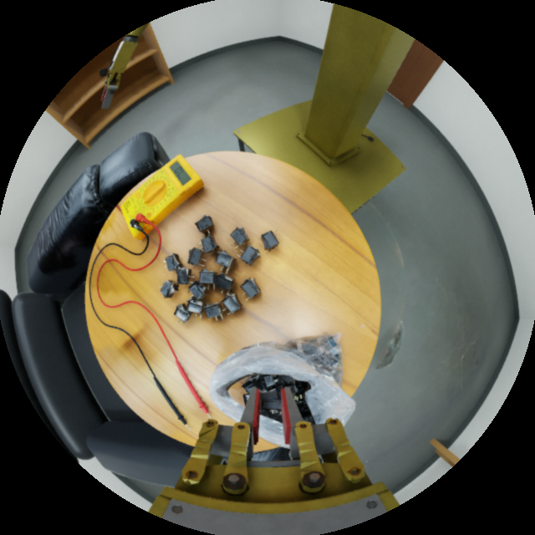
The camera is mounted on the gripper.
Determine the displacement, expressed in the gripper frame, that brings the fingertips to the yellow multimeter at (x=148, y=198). Left: 16.6 centimetres / up: 22.2 centimetres / forward: 4.0 centimetres
